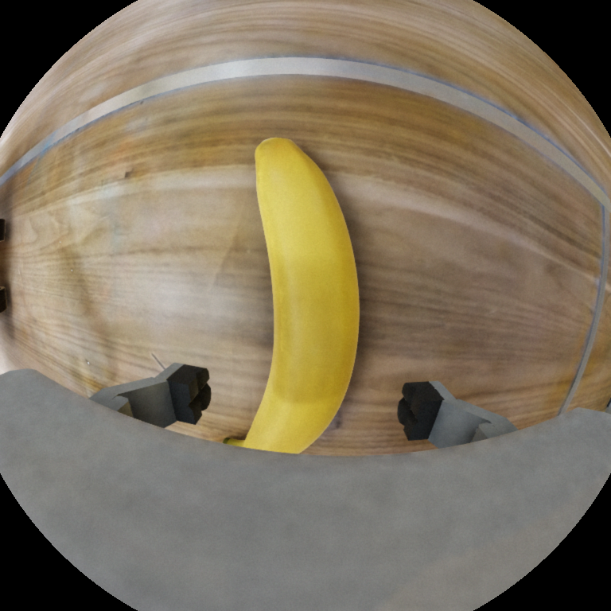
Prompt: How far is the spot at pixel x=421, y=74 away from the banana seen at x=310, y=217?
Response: 134 millimetres

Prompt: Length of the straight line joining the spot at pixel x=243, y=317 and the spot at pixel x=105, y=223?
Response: 121 millimetres

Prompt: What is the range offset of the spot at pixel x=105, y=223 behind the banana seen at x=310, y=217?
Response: 36 millimetres

